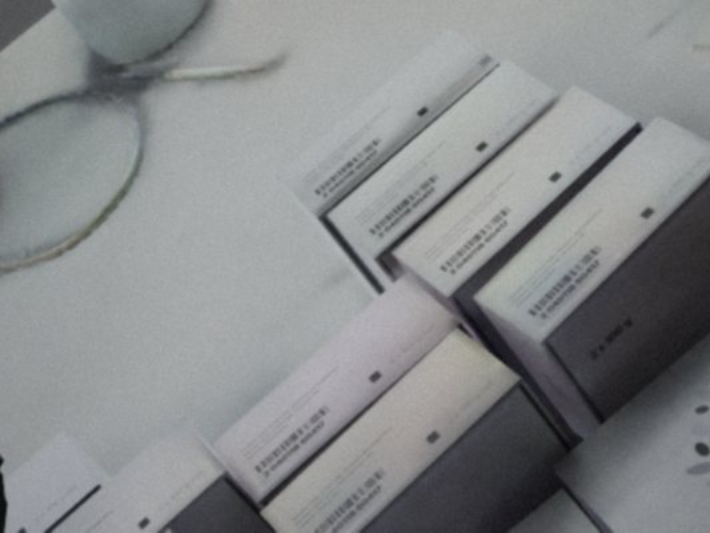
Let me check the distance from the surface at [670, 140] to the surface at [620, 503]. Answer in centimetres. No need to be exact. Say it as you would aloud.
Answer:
Fourteen centimetres
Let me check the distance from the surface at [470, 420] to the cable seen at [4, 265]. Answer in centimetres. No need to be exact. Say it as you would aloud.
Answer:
Forty-seven centimetres
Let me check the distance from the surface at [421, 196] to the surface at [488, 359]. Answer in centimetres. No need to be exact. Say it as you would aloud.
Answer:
Eleven centimetres
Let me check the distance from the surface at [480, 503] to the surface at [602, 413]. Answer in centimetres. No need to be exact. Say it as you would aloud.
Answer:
Six centimetres
